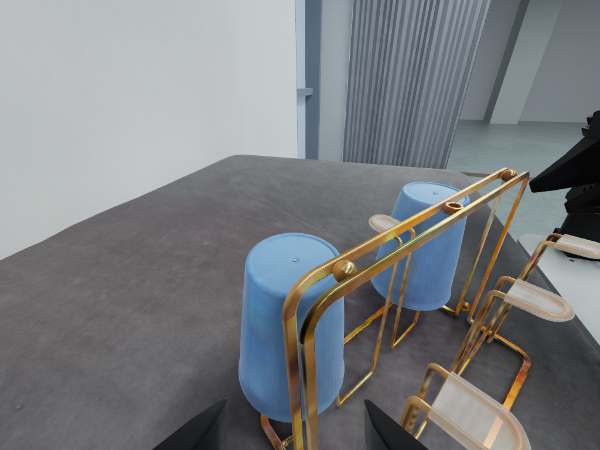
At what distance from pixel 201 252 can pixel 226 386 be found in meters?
0.23

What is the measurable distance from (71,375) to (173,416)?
0.377 ft

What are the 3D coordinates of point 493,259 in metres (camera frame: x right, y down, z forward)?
(0.183, 0.033, 0.242)

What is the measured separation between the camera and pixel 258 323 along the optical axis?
14.0 centimetres

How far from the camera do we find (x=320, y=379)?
159 mm

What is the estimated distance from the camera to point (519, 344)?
0.26 metres

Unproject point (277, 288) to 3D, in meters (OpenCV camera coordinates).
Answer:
(-0.011, 0.032, 0.130)

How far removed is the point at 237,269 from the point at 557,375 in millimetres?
361

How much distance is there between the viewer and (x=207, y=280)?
0.35 meters

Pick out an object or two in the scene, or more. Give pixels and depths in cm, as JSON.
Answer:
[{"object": "gold wire cup rack", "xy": [470, 413], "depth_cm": 8.2}]

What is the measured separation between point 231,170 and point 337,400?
70.3cm

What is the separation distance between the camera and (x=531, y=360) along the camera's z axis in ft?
0.81

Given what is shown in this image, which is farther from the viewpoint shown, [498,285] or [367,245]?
[498,285]

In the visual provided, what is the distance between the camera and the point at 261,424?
20.2cm

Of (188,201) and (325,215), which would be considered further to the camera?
(188,201)

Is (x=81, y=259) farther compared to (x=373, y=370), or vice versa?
(x=81, y=259)

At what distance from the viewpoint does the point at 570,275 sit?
35.3cm

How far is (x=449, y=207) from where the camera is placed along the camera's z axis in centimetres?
14.6
